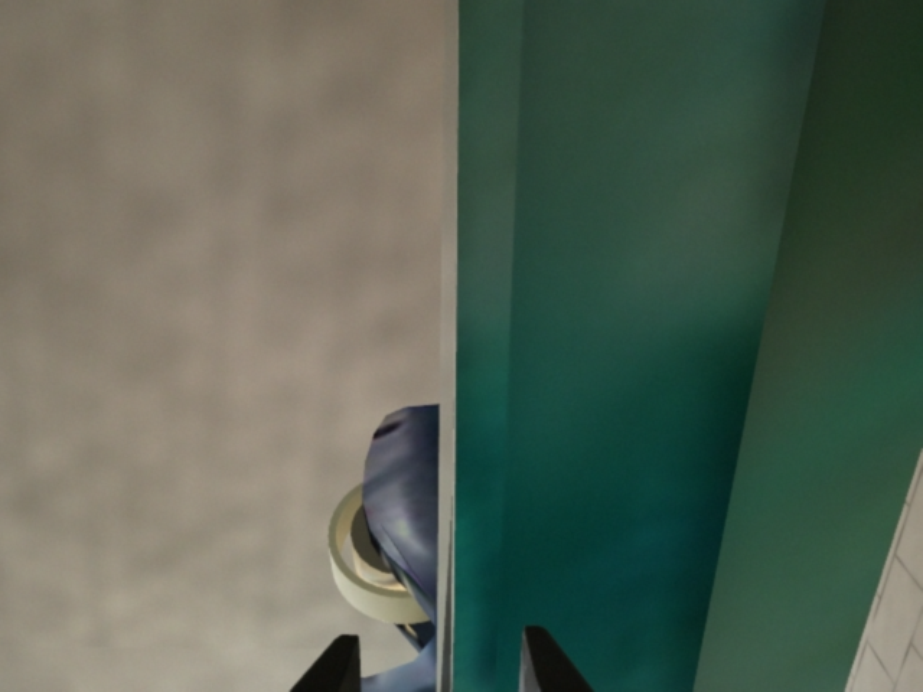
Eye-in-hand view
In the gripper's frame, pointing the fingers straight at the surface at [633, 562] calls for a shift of 40 mm to the right and 17 mm down.
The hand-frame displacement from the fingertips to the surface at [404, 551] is 26 mm to the left, 145 mm down and 229 mm forward.
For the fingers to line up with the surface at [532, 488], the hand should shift 17 mm to the right.
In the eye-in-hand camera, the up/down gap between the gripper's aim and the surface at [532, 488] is 2 mm up.
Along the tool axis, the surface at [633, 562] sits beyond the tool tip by 48 mm.
